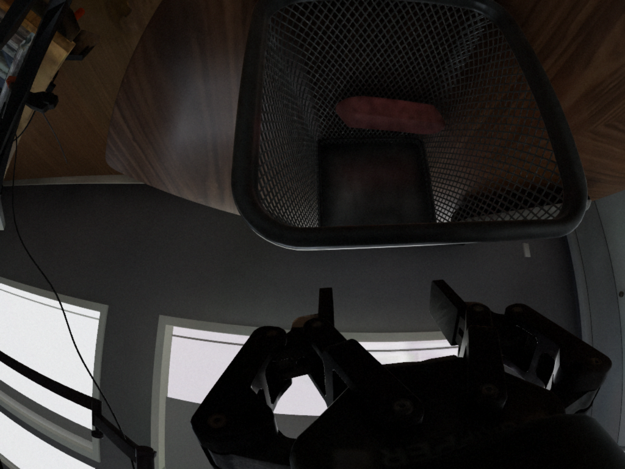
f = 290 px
**From the viewpoint of this shot, is the grey mesh penholder at (367,192) under 10 in away? (Y/N)**
Y.

**Depth to the pink eraser at (426,115), please. Give it in inches. Just the number.**
5.2

**From this vantage point, how far off is the spot at pixel (360,300) (inches)? Just the number.**
67.7

**For this image, determine the depth of the spot at pixel (373,279). Give it in inches. Just the number.**
69.7

**how far away is the spot at pixel (149,327) from the camera in this shot
Give it in inches. Just the number.**
62.5

